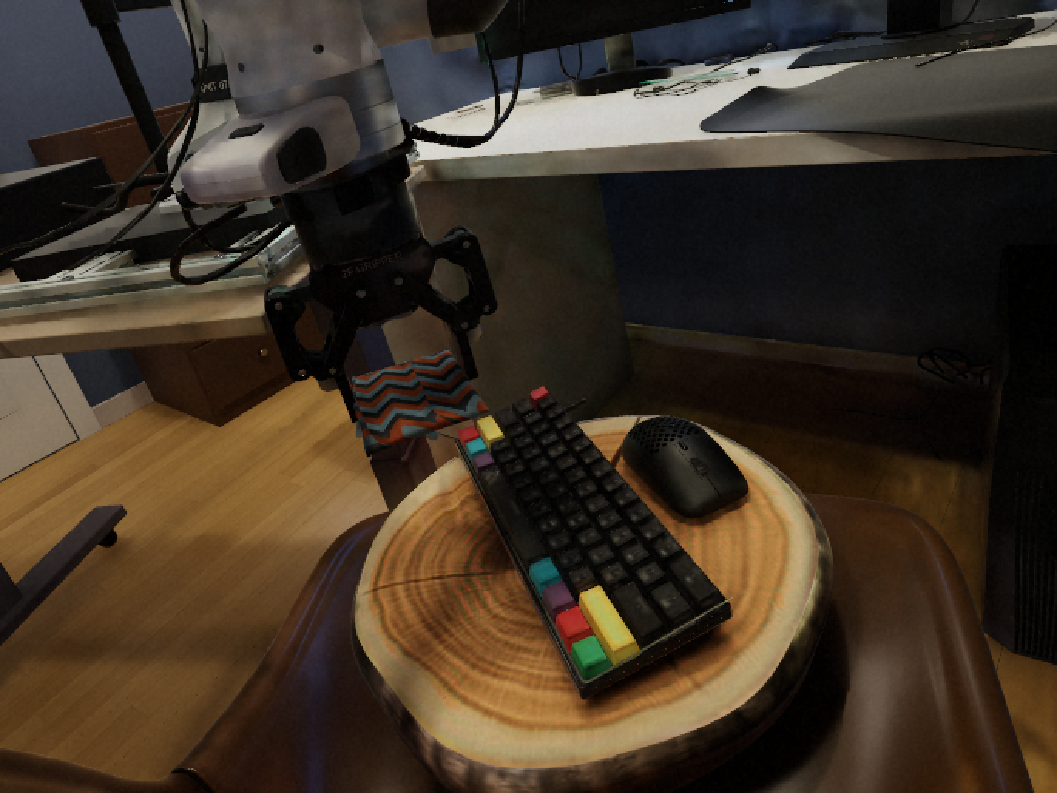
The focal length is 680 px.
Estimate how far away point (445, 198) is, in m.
1.208
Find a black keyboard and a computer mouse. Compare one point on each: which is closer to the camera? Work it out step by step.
Black keyboard: at (630, 562), depth ~ 43.9 cm
Computer mouse: at (673, 445), depth ~ 52.4 cm
Depths: 43.9 < 52.4
Closer to the camera: black keyboard
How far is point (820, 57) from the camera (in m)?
1.122
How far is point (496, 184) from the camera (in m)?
1.311
